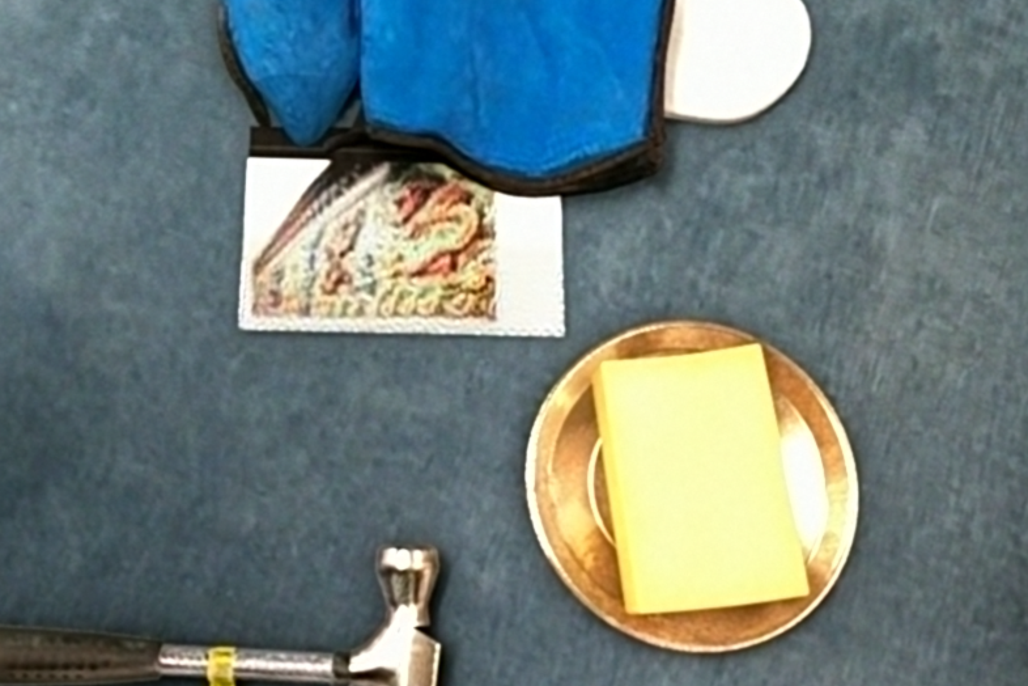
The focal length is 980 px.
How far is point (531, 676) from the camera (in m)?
0.402
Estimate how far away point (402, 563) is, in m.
0.385
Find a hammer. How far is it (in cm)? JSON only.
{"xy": [47, 655], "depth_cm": 37.4}
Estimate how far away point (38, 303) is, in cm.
42.9
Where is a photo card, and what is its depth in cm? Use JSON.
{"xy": [402, 210], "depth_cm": 44.5}
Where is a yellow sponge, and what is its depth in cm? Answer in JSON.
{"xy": [721, 424], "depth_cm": 39.8}
